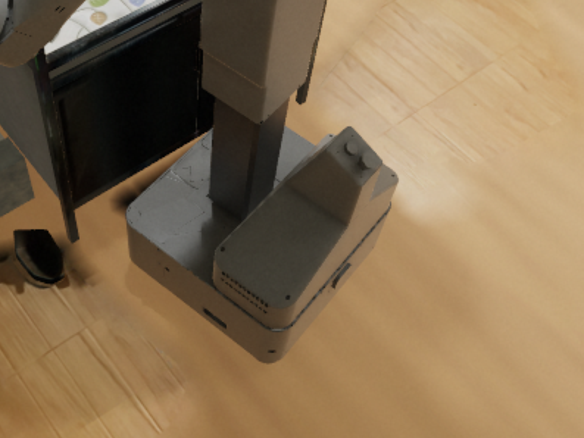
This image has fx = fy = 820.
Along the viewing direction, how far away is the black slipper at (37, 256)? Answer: About 2.11 m.
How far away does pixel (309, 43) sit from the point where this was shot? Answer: The camera is 1.59 m from pixel (309, 43).
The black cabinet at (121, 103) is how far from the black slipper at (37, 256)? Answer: About 0.51 m, straight-line.
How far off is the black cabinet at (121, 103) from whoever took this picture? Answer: Its depth is about 1.88 m.
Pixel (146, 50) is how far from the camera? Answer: The depth is 1.80 m.
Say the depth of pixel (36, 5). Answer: 1.02 m, roughly.
